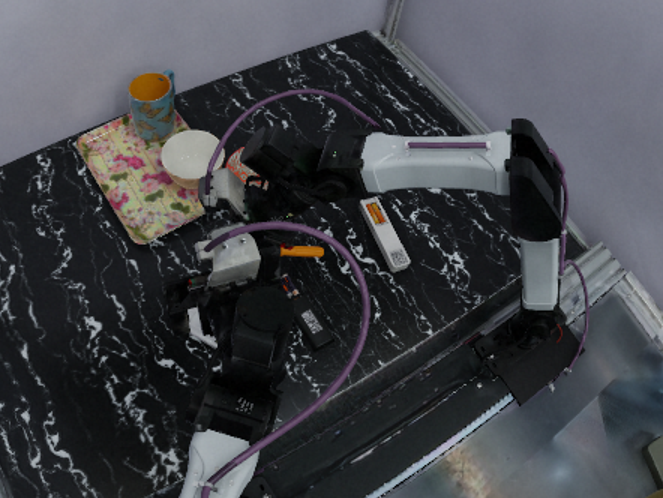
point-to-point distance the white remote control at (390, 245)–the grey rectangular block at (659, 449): 630 mm
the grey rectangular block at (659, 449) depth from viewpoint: 873 mm
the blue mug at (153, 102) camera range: 972 mm
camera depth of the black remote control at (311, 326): 914 mm
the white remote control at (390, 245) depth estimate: 1009 mm
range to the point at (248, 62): 1234 mm
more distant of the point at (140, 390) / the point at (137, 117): The point at (137, 117)
